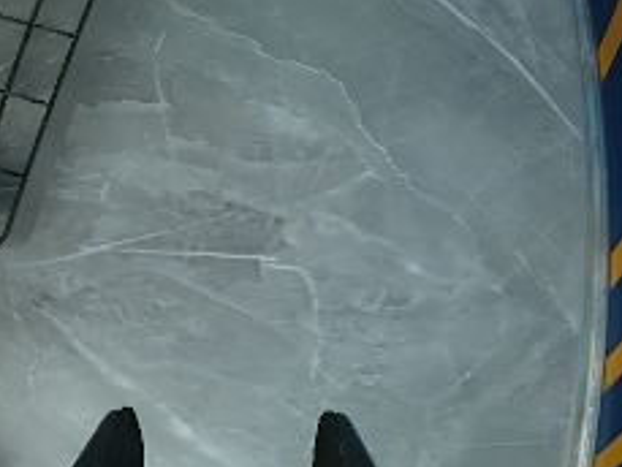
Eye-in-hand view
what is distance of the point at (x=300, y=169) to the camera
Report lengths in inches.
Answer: around 12 in
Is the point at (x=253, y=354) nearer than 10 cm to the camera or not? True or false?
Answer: false
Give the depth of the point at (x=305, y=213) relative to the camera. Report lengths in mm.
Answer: around 310 mm
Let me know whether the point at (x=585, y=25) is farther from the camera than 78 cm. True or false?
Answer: false
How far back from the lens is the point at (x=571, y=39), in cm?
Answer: around 37 cm
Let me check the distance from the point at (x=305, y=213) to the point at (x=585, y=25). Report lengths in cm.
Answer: around 31 cm
